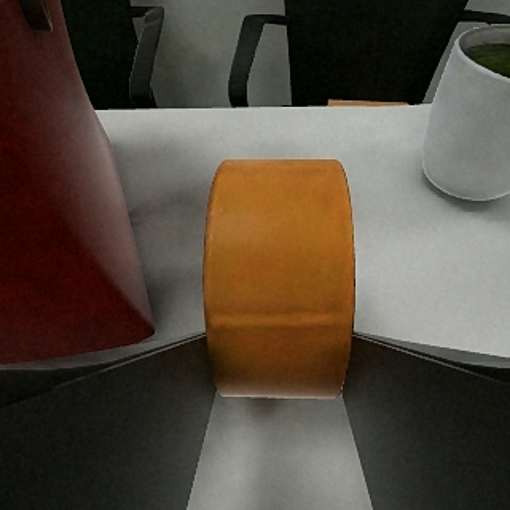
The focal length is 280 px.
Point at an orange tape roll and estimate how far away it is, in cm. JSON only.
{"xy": [300, 276], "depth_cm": 7.5}
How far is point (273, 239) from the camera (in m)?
0.077
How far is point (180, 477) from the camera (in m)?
0.062
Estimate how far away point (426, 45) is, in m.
0.678
